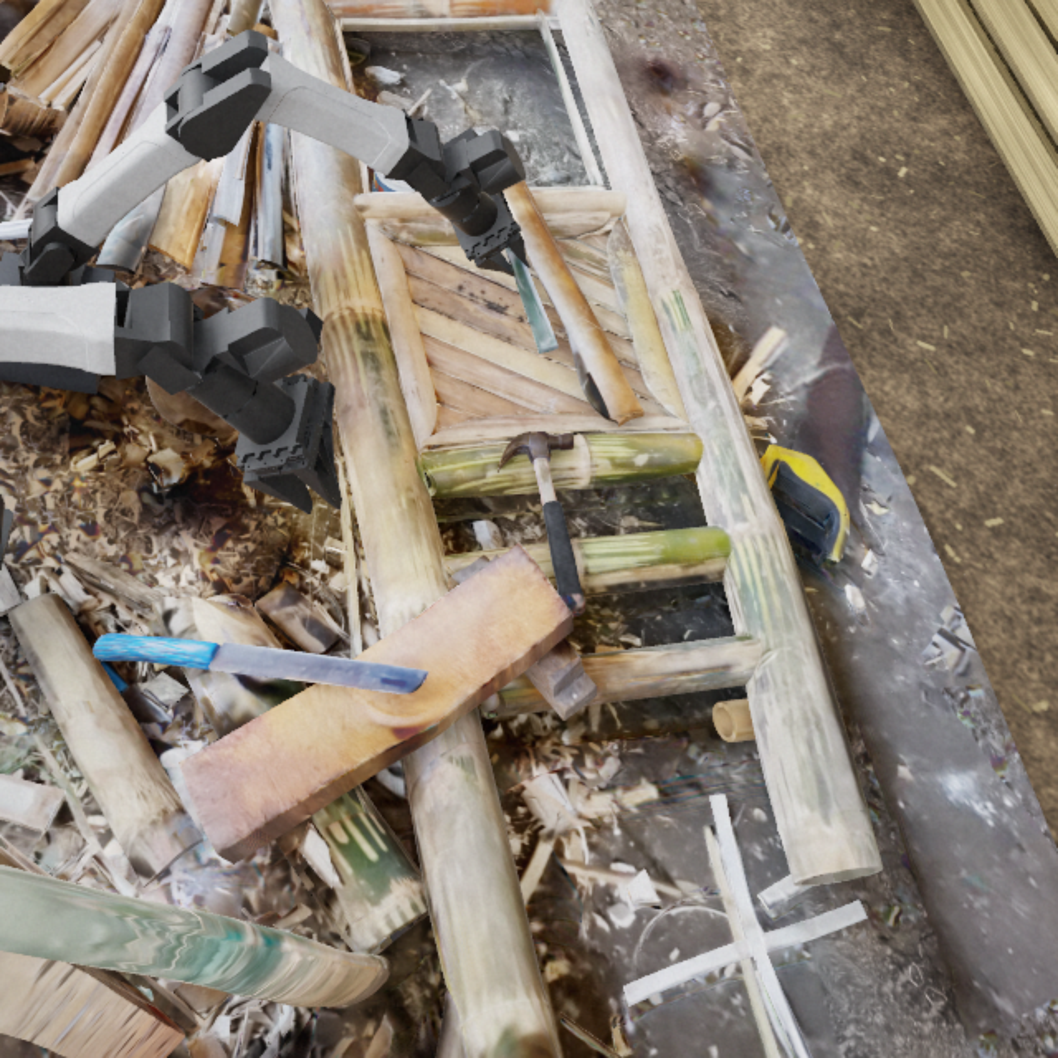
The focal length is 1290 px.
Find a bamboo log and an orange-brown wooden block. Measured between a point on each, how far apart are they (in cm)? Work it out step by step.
Bamboo log: at (382, 865), depth: about 138.2 cm
Orange-brown wooden block: at (486, 612), depth: about 141.7 cm
Offset across the image: about 29.0 cm
Depth offset = 141.7 - 138.2 = 3.5 cm
Total distance = sqrt(offset across the image^2 + depth offset^2) = sqrt(29.0^2 + 3.5^2) = 29.2 cm
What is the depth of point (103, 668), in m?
1.48
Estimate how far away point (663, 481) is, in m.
1.84
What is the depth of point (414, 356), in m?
1.75
